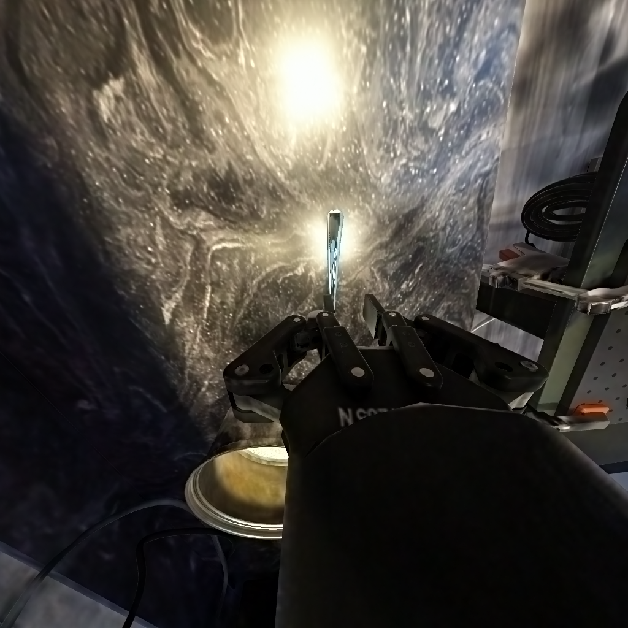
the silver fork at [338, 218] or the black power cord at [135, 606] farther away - the black power cord
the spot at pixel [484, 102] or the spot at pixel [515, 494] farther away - the spot at pixel [484, 102]
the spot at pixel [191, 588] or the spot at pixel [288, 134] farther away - the spot at pixel [191, 588]
